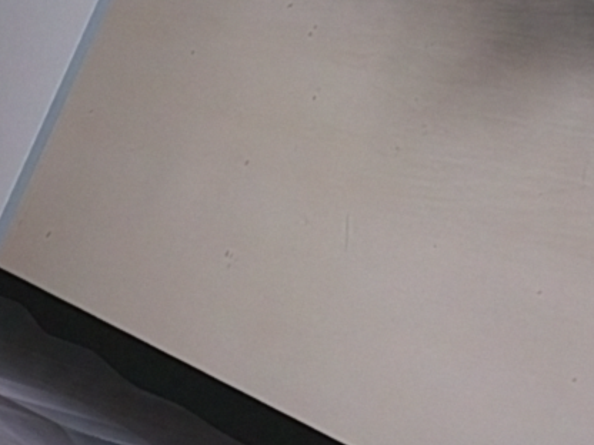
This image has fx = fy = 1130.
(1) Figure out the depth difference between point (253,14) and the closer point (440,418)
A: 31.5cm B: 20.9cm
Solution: A
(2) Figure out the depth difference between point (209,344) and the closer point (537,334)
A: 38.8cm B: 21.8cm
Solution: B
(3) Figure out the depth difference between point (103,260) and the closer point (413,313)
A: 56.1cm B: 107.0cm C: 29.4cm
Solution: C
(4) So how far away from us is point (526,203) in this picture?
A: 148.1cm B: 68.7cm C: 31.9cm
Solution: B
